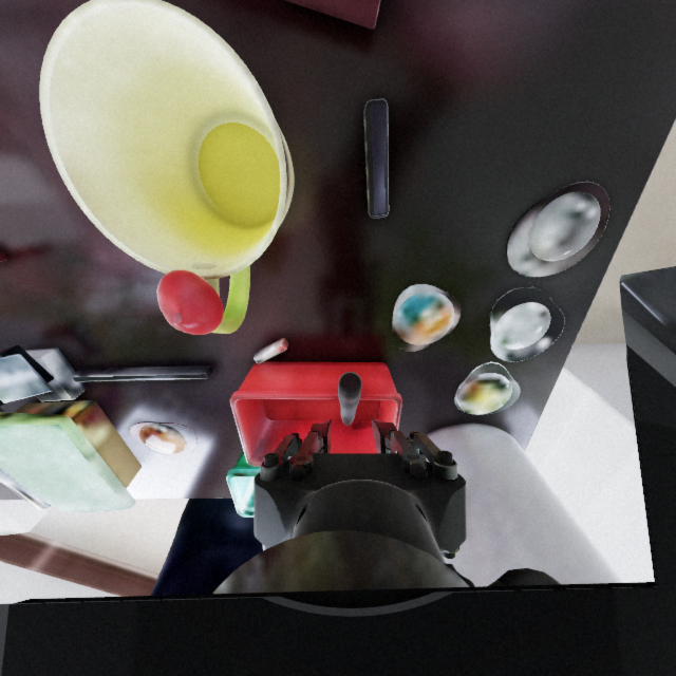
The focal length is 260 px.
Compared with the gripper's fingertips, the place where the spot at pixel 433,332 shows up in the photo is higher.
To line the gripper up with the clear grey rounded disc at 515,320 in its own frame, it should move 151 millimeters to the right and 91 millimeters up.
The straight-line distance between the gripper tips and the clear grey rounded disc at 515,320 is 176 millimeters.
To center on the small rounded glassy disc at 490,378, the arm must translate right.
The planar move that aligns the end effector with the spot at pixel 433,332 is 77 millimeters to the right and 80 millimeters up.
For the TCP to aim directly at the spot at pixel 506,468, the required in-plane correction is 152 millimeters to the right and 53 millimeters down.
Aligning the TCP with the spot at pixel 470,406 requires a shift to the right.
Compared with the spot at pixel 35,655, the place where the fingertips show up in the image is higher.
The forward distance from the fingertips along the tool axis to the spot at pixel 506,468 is 29 millimeters.
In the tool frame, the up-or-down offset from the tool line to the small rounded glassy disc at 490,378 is 33 millimeters up.
